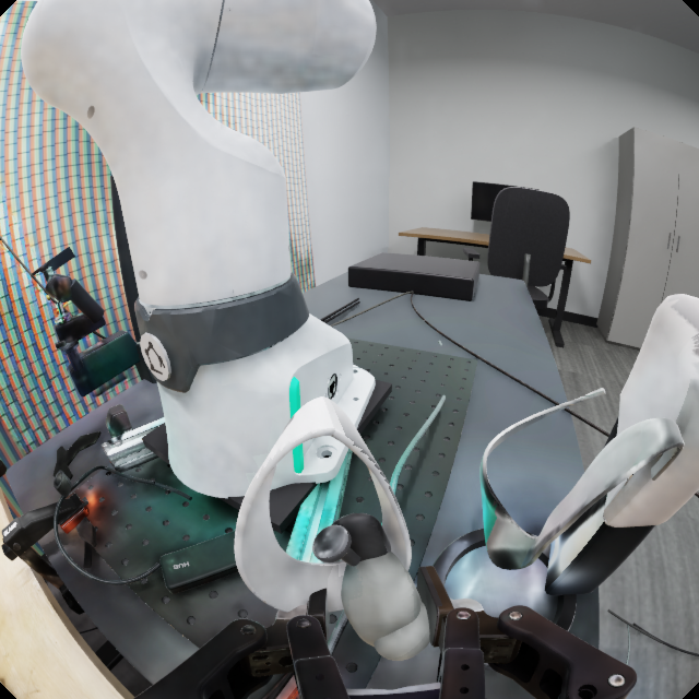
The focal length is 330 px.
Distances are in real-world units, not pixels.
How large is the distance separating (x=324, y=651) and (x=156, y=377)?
183 mm

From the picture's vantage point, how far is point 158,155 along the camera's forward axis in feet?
0.42

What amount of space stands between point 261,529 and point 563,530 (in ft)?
0.41

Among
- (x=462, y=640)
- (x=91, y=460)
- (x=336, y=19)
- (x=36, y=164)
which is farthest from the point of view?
(x=36, y=164)

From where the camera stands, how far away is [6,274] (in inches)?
20.12

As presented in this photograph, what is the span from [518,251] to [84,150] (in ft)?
6.52

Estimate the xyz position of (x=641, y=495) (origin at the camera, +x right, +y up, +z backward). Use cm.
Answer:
(13.0, -6.5, -9.7)

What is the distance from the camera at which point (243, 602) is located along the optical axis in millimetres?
164

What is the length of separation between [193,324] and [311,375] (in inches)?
3.78

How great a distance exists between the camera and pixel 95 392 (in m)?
0.82

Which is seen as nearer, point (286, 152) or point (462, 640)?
point (462, 640)

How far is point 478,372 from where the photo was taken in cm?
45.1

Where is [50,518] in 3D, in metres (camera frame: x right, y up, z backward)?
(-0.246, -0.139, -0.169)

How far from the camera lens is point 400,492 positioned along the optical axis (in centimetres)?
25.6

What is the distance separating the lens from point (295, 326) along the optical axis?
0.22 m

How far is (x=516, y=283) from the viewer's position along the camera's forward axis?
0.95m
